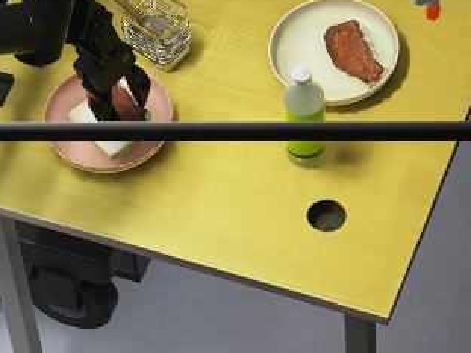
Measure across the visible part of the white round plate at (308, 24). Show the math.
Actual span ≈ 20.6 cm
Edge pixels: (277, 24), (392, 73)
Span in the image = √((392 - 277)² + (73 - 24)²) = 125 px
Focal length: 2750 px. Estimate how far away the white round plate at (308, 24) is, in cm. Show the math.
Depth = focal length × actual span / span in the image = 2750 × 20.6 / 125 = 453.2 cm
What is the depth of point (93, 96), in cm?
428.2
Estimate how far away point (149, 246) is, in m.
4.33
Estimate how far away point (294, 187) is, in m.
4.35
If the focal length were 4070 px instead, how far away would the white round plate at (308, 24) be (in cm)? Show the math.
Depth = focal length × actual span / span in the image = 4070 × 20.6 / 125 = 670.7 cm
